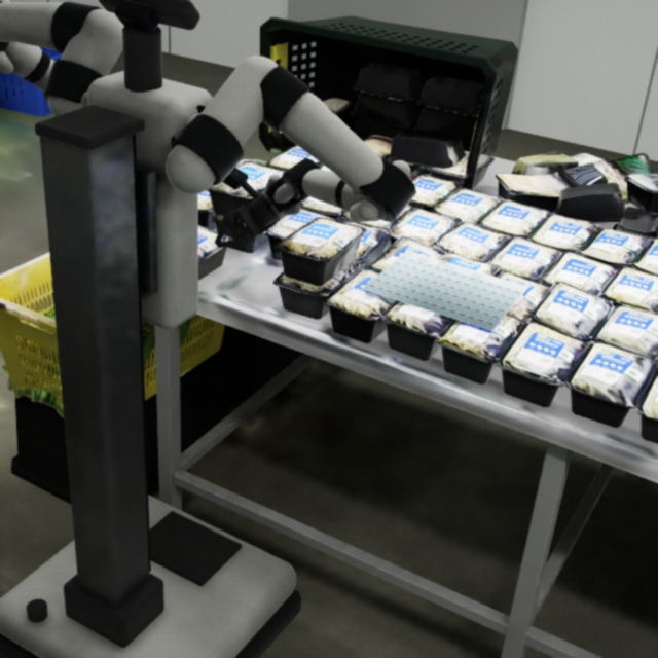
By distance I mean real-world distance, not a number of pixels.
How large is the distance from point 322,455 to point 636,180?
1137mm

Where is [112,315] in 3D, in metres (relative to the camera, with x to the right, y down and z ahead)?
(-0.353, -0.023, 1.605)

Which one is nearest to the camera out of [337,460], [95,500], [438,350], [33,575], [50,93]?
[50,93]

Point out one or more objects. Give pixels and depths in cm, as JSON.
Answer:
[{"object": "sprout pack", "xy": [531, 357], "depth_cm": 176.7}]

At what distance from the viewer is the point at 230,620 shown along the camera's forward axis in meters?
2.005

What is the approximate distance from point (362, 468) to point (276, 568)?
2.243ft

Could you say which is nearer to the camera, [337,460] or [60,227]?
[60,227]

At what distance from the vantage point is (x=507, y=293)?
1.943 meters

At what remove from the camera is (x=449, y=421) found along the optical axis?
3007mm

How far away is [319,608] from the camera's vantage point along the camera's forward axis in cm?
231.4

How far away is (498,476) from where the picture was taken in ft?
9.144

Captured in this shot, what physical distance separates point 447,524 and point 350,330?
89.6cm

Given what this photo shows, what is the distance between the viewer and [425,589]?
2.098m

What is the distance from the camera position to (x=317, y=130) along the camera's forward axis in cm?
153.1

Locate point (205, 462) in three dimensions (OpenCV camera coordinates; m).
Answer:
(-0.347, 0.373, 2.757)

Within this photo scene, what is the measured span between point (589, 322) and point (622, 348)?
9.4cm

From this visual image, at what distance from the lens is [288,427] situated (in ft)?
9.598

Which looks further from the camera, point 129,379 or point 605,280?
point 605,280
